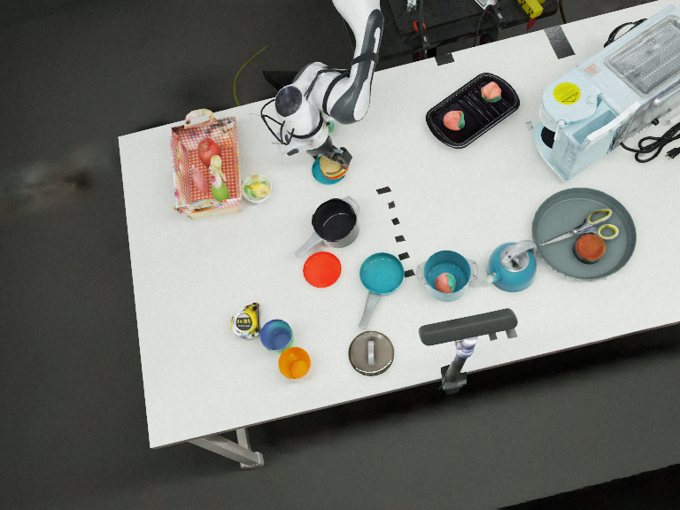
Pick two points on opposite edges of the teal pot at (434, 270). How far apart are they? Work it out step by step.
Physical size ≈ 12.1 cm
Edges: (430, 255), (466, 291)
Size in the image = √((466 - 430)² + (291 - 255)²) = 51 px
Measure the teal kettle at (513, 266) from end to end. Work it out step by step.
Physical size ≈ 12.2 cm
Edges: (486, 266), (537, 266)
Size in the image = 537 - 486 = 51 px
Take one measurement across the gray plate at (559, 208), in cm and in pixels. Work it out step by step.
Physical size ≈ 24.9 cm
Edges: (532, 233), (636, 233)
Size in the image = 636 - 532 = 104 px
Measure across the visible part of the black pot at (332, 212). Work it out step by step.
Physical size ≈ 11.2 cm
Edges: (321, 204), (331, 246)
Size in the image = √((331 - 321)² + (246 - 204)²) = 43 px
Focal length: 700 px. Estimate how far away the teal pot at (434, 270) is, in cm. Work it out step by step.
Distance from the camera = focal length × physical size / size in the image = 700 × 12.1 / 51 = 166.1 cm
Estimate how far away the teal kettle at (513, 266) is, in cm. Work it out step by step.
Distance from the camera = focal length × physical size / size in the image = 700 × 12.2 / 51 = 167.5 cm
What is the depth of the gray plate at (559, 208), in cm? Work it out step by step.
Distance from the camera = focal length × physical size / size in the image = 700 × 24.9 / 104 = 167.6 cm
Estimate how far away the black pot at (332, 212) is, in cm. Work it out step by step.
Distance from the camera = focal length × physical size / size in the image = 700 × 11.2 / 43 = 182.3 cm
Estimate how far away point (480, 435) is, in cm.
234.3
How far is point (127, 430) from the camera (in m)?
2.49
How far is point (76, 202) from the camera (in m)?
2.88
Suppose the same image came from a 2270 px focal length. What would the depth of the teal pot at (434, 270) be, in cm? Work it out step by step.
Distance from the camera = focal length × physical size / size in the image = 2270 × 12.1 / 51 = 538.6 cm
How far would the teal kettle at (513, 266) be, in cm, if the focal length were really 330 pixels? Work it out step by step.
Distance from the camera = focal length × physical size / size in the image = 330 × 12.2 / 51 = 78.9 cm
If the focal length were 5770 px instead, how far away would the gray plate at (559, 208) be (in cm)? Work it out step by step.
Distance from the camera = focal length × physical size / size in the image = 5770 × 24.9 / 104 = 1381.5 cm
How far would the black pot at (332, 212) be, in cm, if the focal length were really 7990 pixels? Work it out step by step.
Distance from the camera = focal length × physical size / size in the image = 7990 × 11.2 / 43 = 2081.1 cm
